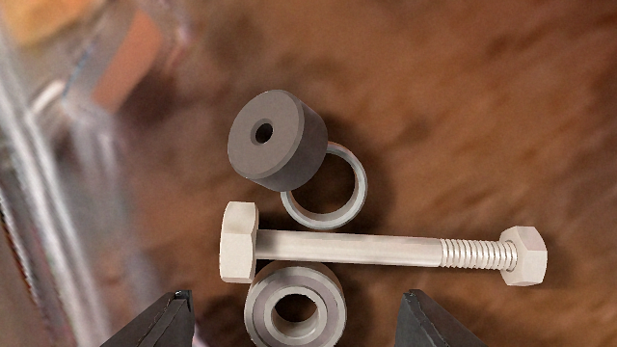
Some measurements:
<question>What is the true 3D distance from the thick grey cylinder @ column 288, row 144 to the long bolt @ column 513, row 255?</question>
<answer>0.05 m</answer>
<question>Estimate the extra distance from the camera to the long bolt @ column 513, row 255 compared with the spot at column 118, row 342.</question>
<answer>0.02 m</answer>
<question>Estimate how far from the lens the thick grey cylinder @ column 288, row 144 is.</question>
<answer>0.08 m</answer>
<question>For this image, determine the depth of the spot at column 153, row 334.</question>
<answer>0.07 m</answer>
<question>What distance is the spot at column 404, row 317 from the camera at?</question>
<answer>0.09 m</answer>
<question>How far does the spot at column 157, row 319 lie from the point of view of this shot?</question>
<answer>0.08 m</answer>
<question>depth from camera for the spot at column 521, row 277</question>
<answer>0.09 m</answer>
